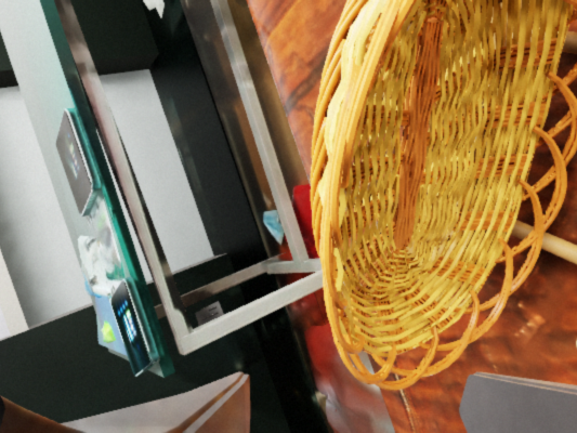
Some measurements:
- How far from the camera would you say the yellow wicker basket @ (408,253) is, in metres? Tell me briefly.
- About 0.239 m.
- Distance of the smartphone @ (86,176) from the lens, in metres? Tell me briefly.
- 0.964 m, roughly.
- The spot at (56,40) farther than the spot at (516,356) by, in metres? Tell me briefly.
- Roughly 0.655 m.
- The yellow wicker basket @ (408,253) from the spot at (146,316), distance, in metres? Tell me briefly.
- Looks like 0.874 m.
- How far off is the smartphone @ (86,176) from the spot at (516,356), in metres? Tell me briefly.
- Around 0.898 m, point to point.
